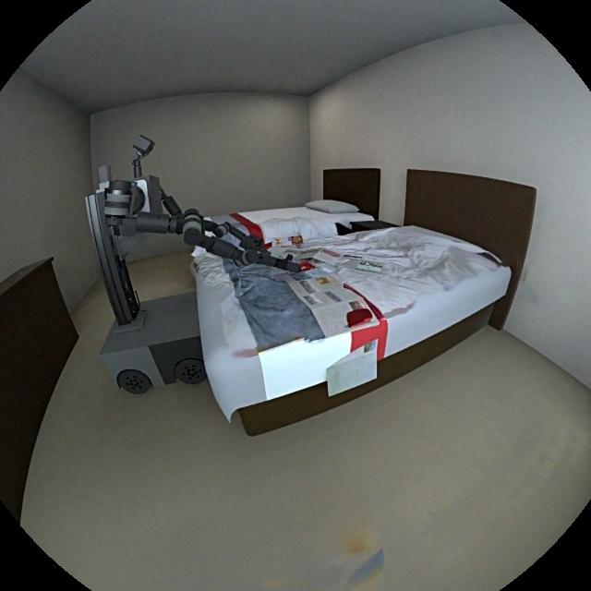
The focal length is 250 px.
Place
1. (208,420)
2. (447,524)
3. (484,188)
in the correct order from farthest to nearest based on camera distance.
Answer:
(484,188), (208,420), (447,524)

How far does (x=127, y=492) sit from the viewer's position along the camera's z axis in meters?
0.61

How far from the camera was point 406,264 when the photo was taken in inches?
52.52

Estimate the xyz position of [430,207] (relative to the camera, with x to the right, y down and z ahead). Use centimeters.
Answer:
(124.7, -81.3, 194.6)

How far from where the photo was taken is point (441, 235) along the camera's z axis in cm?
163.9

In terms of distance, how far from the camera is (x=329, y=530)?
56.9 cm

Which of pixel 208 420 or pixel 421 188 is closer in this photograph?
pixel 208 420

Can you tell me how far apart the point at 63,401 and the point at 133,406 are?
1.897 ft

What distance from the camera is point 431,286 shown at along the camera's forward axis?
1.04 metres

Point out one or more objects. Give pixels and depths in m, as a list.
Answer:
- pale green brochure (356, 261): 1.321 m
- white bedding (420, 292): 0.995 m
- open brochure (339, 301): 0.915 m

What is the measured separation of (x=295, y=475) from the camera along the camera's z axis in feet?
2.58

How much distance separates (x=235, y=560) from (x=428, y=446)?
35.01 inches

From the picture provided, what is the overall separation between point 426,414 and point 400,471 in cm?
34.8

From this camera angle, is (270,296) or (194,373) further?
(194,373)

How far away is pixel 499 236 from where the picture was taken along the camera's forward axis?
1385 mm

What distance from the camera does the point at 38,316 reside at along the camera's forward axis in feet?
3.28

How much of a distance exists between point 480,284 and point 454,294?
1.016 ft

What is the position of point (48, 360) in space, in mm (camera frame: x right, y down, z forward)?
(-1657, 437, 1023)
